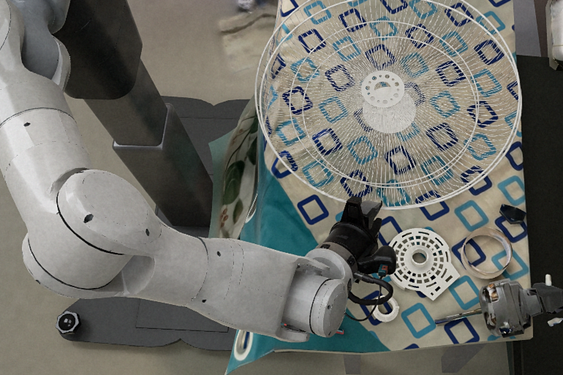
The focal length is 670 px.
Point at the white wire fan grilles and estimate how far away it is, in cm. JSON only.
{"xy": [400, 107], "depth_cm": 121.6}
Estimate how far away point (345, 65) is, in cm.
125.9
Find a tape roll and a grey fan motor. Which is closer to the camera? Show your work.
Tape roll: at (508, 250), depth ≈ 112.2 cm
Grey fan motor: at (508, 316), depth ≈ 101.5 cm
Depths: 101.5 < 112.2
Answer: grey fan motor
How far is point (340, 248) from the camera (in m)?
0.945
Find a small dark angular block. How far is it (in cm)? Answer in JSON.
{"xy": [514, 218], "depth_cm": 114.8}
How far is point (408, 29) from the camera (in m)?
1.325
